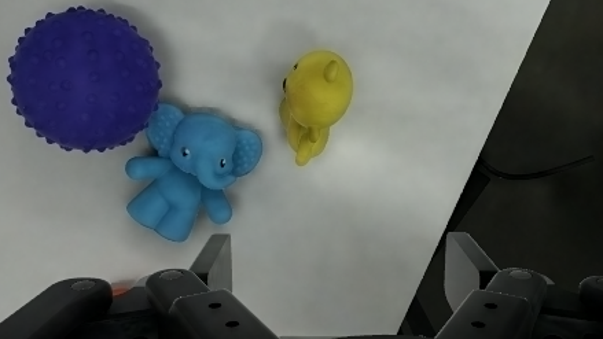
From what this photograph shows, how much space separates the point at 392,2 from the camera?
1.295 feet

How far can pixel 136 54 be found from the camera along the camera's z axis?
13.33 inches

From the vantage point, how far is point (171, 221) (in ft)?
1.291

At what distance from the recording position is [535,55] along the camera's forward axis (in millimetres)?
1033

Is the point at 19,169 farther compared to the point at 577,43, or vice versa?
the point at 577,43

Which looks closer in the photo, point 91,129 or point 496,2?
point 91,129

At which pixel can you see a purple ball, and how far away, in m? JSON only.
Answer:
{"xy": [74, 92], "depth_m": 0.319}

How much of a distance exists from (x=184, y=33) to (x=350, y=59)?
0.112 metres

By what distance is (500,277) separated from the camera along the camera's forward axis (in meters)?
0.135

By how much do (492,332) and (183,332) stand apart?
0.182 feet

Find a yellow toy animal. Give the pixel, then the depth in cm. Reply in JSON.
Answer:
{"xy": [313, 84], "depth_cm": 33.0}

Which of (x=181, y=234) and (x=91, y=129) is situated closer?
(x=91, y=129)

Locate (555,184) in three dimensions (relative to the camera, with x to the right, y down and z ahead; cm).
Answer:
(46.8, 2.8, 108.0)

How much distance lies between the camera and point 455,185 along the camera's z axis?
42.1 cm

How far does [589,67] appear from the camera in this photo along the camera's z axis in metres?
1.039

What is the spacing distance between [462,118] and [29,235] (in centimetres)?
31.3

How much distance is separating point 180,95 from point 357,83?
0.120 m

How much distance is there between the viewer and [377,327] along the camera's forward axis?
0.441 meters

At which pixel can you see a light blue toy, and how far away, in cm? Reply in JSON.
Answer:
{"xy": [179, 184], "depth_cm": 38.7}

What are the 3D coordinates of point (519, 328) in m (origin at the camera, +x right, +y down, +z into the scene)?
(0.039, 0.029, 0.105)
